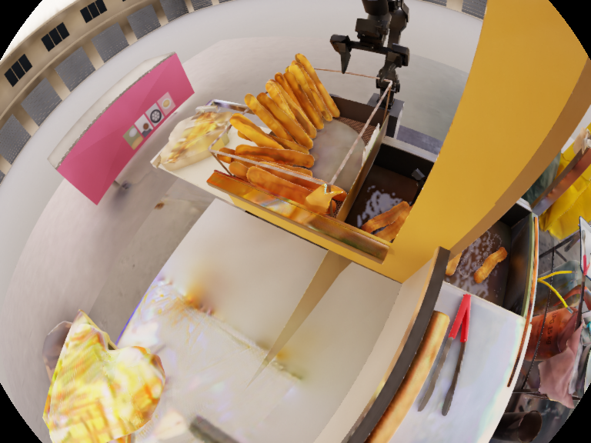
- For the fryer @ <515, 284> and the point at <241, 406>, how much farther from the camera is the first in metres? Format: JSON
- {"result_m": 0.080}
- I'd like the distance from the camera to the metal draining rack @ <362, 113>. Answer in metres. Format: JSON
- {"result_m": 0.749}
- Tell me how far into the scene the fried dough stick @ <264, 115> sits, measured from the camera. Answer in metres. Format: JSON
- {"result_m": 0.610}
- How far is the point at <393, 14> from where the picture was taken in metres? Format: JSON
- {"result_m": 0.510}
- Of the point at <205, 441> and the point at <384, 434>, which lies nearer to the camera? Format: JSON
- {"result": "point at <384, 434>"}
